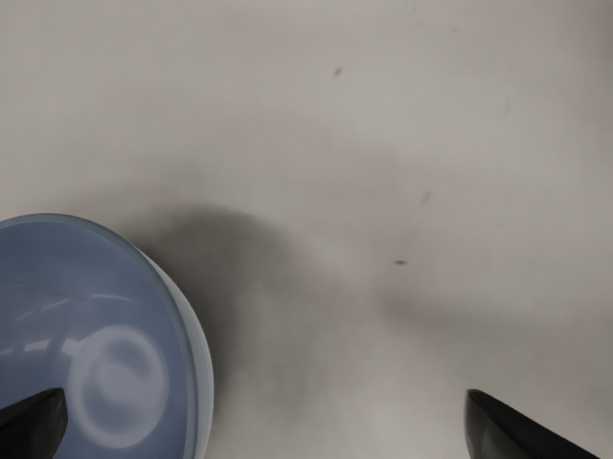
How far is pixel (575, 229) displaced vertically from the end effector's aim, in the end effector frame (meters)?
Answer:
0.024 m up
Looking at the image, is pixel (575, 229) situated on the gripper's left or right?
Answer:
Right
Tool tip moves 0.038 m along its heading. Still short of pixel (405, 314) afterwards? True or false?
Answer:
True
